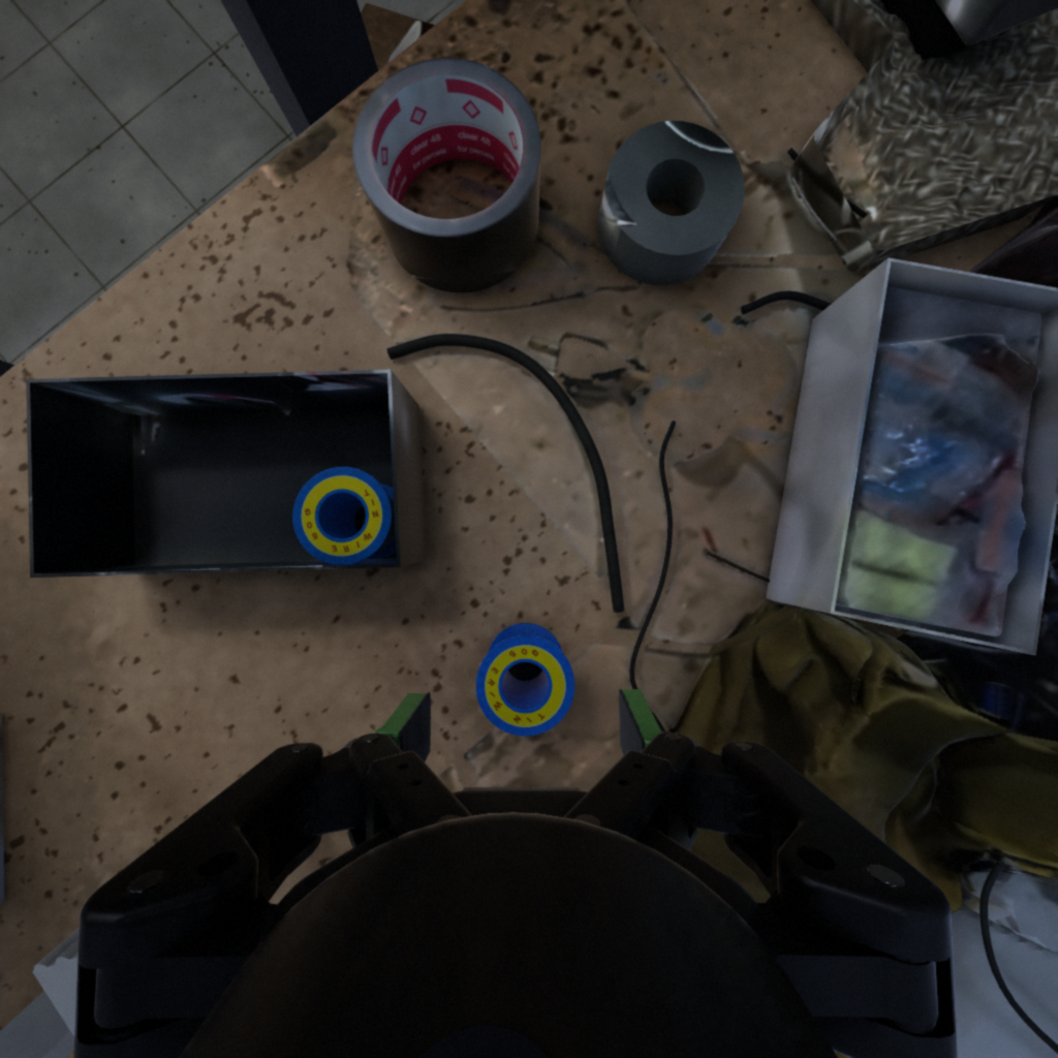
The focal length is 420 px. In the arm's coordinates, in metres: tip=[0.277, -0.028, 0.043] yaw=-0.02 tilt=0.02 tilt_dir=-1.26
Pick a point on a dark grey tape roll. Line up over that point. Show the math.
Dark grey tape roll: at (665, 149)
Going straight down, the gripper lands at: (524, 662)
Offset right in the picture ≈ 0.082 m
Offset up in the picture ≈ 0.301 m
Picture right, in the arm's axes = (cos(yaw), sin(yaw)) = (cos(-0.02), sin(-0.02)) = (1.000, -0.020)
Picture up, in the arm's axes = (-sin(yaw), cos(yaw)) = (0.020, 1.000)
Move = offset right × picture right + offset up × picture up = 0.082 × (1.000, -0.020) + 0.301 × (0.020, 1.000) = (0.088, 0.299) m
Goal = tip + move = (0.277, -0.028) + (0.088, 0.299) = (0.365, 0.271) m
Distance to move = √(0.088² + 0.299²) = 0.312 m
Already lined up (within 0.02 m)? 0.312 ≥ 0.02, so no
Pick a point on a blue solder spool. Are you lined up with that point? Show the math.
Blue solder spool: at (531, 717)
Going straight down, the gripper lands at: (524, 662)
Offset right in the picture ≈ 0.004 m
Offset up in the picture ≈ -0.014 m
Picture right, in the arm's axes = (cos(yaw), sin(yaw)) = (cos(-0.02), sin(-0.02)) = (1.000, -0.020)
Picture up, in the arm's axes = (-sin(yaw), cos(yaw)) = (0.020, 1.000)
Move = offset right × picture right + offset up × picture up = 0.004 × (1.000, -0.020) + (-0.014) × (0.020, 1.000) = (0.004, -0.014) m
Goal = tip + move = (0.277, -0.028) + (0.004, -0.014) = (0.281, -0.042) m
Distance to move = √(0.004² + (-0.014)²) = 0.015 m
Lined up (within 0.02 m)? 0.015 < 0.02, so yes
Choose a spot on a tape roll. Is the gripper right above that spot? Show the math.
Tape roll: at (469, 98)
Going straight down, the gripper lands at: (524, 662)
Offset right in the picture ≈ -0.030 m
Offset up in the picture ≈ 0.319 m
Picture right, in the arm's axes = (cos(yaw), sin(yaw)) = (cos(-0.02), sin(-0.02)) = (1.000, -0.020)
Picture up, in the arm's axes = (-sin(yaw), cos(yaw)) = (0.020, 1.000)
Move = offset right × picture right + offset up × picture up = -0.030 × (1.000, -0.020) + 0.319 × (0.020, 1.000) = (-0.024, 0.320) m
Goal = tip + move = (0.277, -0.028) + (-0.024, 0.320) = (0.253, 0.292) m
Distance to move = √((-0.024)² + 0.320²) = 0.321 m
Lined up (within 0.02 m)? 0.321 ≥ 0.02, so no
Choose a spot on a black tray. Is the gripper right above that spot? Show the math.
Black tray: at (211, 442)
Going straight down, the gripper lands at: (524, 662)
Offset right in the picture ≈ -0.194 m
Offset up in the picture ≈ 0.136 m
Picture right, in the arm's axes = (cos(yaw), sin(yaw)) = (cos(-0.02), sin(-0.02)) = (1.000, -0.020)
Picture up, in the arm's axes = (-sin(yaw), cos(yaw)) = (0.020, 1.000)
Move = offset right × picture right + offset up × picture up = -0.194 × (1.000, -0.020) + 0.136 × (0.020, 1.000) = (-0.191, 0.140) m
Goal = tip + move = (0.277, -0.028) + (-0.191, 0.140) = (0.086, 0.112) m
Distance to move = √((-0.191)² + 0.140²) = 0.237 m
Lined up (within 0.02 m)? 0.237 ≥ 0.02, so no
